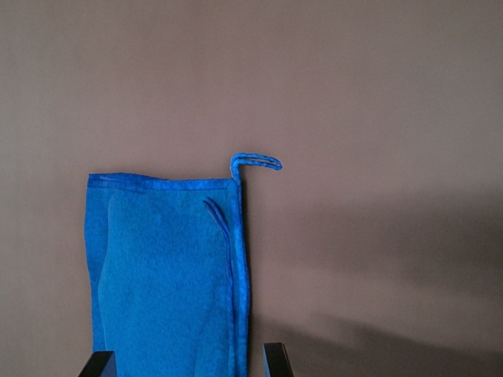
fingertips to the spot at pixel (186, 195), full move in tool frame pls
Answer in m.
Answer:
left 0.010 m, up 0.053 m and forward 0.107 m
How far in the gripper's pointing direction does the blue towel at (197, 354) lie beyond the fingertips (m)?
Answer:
0.100 m
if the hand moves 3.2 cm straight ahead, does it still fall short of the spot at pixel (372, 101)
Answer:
yes
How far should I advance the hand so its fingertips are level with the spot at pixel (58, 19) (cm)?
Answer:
21.5 cm
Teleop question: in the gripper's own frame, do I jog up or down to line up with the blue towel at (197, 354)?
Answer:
down
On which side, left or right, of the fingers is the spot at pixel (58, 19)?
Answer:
left
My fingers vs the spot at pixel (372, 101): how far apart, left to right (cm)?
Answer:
right 7.6 cm
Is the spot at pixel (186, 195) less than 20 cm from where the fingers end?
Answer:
yes
